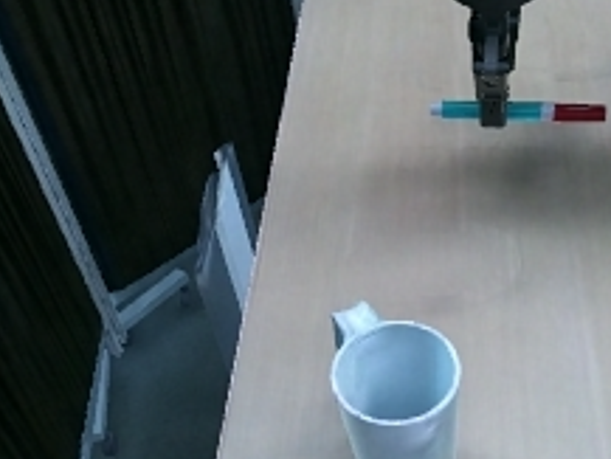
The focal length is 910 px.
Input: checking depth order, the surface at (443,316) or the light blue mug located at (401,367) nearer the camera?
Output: the light blue mug located at (401,367)
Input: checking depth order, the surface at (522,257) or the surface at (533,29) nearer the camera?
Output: the surface at (522,257)
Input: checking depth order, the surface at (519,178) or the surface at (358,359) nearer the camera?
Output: the surface at (358,359)
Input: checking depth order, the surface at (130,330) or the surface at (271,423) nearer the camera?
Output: the surface at (271,423)
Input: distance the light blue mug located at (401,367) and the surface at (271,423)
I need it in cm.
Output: 11.7 cm
